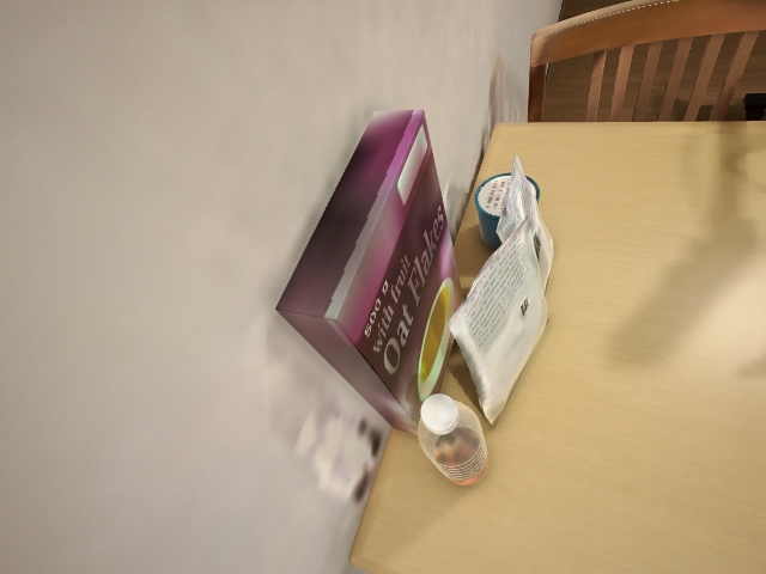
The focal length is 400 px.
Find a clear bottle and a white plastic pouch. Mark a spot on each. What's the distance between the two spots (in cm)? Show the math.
Clear bottle: at (457, 451), depth ~ 34.3 cm
White plastic pouch: at (503, 317), depth ~ 41.1 cm
Gap across the image ~ 12.4 cm
Depth gap = 41.1 - 34.3 = 6.8 cm
Total distance = sqrt(gap across the image**2 + depth gap**2) = sqrt(12.4**2 + 6.8**2) = 14.1 cm
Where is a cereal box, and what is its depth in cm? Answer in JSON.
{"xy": [376, 219], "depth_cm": 28.1}
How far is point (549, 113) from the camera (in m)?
1.879
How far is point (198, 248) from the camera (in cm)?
21.2
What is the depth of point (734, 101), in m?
1.627
